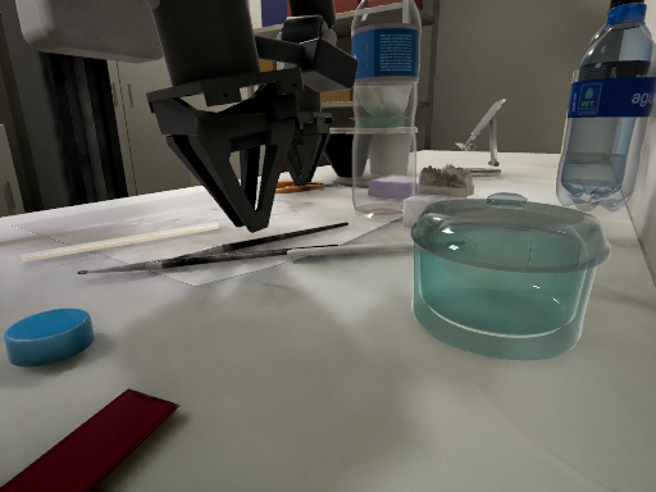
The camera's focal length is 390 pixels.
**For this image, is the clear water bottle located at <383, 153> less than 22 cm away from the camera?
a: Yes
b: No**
b

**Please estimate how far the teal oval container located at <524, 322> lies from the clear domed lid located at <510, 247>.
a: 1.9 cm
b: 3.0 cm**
b

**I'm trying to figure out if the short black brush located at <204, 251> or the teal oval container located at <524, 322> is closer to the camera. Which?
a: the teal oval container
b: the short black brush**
a

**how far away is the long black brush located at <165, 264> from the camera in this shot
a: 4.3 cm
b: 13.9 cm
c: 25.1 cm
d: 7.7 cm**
c

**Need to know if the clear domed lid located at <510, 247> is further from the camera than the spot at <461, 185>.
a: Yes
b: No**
b

